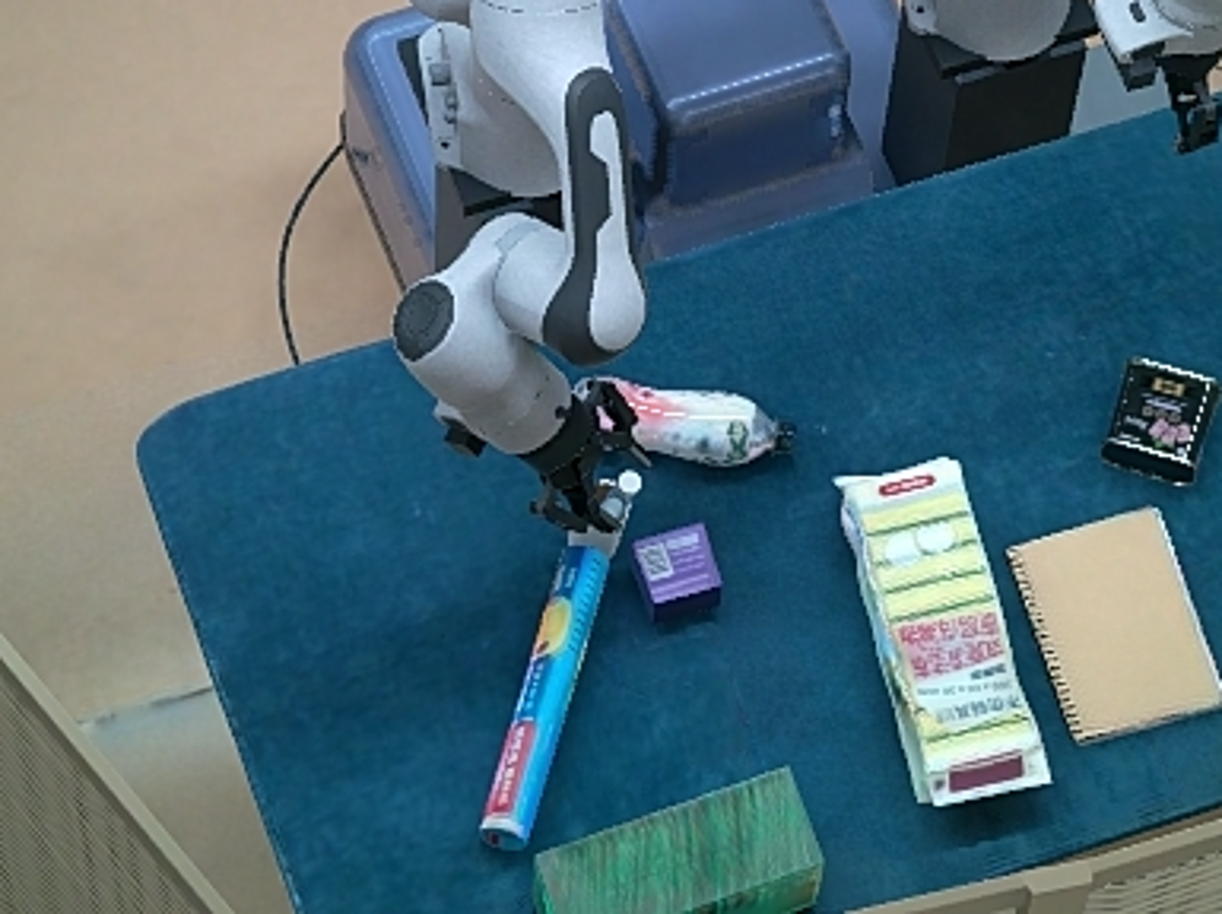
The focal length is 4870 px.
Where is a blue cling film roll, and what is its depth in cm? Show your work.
Position in the image: (509, 801)
Edge pixels: (500, 847), (590, 546)
Apparent size = sqrt((590 - 500)^2 + (847 - 546)^2) = 314 px
Physical size ≈ 29.7 cm
Distance from the camera = focal length * physical size / apparent size = 4870 * 29.7 / 314 = 460.6 cm
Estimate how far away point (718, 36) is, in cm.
482.9
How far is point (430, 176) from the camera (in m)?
5.148
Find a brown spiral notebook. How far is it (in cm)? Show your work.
Position in the image: (1122, 677)
Edge pixels: (1041, 655), (1190, 601)
Apparent size = sqrt((1190 - 1041)^2 + (655 - 601)^2) = 158 px
Physical size ≈ 15.2 cm
Distance from the camera = focal length * physical size / apparent size = 4870 * 15.2 / 158 = 468.5 cm
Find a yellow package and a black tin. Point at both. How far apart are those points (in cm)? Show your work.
Yellow package: pixel (928, 582), depth ≈ 447.7 cm
Black tin: pixel (1188, 401), depth ≈ 461.6 cm
Difference across the image ≈ 30.0 cm
Depth difference = 461.6 - 447.7 = 13.9 cm
Total distance = sqrt(difference across the image^2 + depth difference^2) = sqrt(30.0^2 + 13.9^2) = 33.1 cm
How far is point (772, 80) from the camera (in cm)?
481.2
